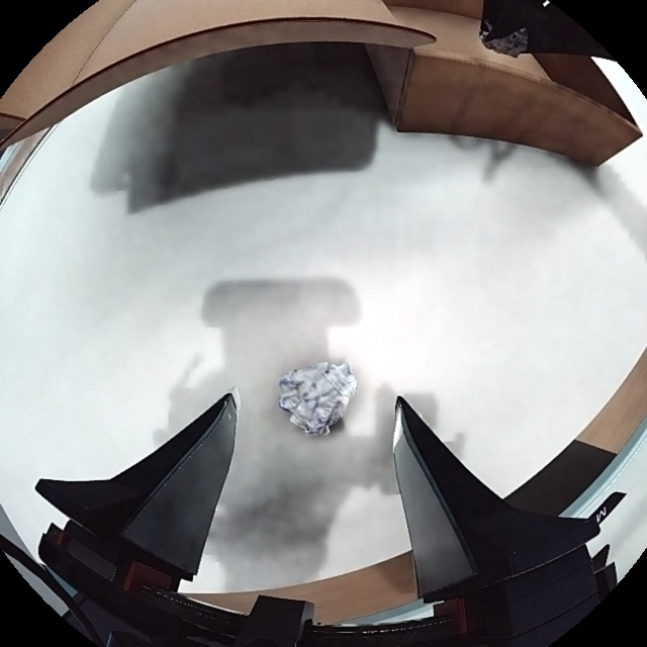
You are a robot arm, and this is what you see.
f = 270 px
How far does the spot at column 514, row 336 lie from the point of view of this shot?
About 12.2 centimeters from the camera.
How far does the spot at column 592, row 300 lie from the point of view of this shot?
About 11.6 centimeters from the camera.
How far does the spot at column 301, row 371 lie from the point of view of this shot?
About 10.9 centimeters from the camera.
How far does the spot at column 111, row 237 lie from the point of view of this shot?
About 14.1 centimeters from the camera.
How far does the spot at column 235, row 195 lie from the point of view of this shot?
About 13.4 centimeters from the camera.
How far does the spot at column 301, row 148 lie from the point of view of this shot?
About 13.1 centimeters from the camera.
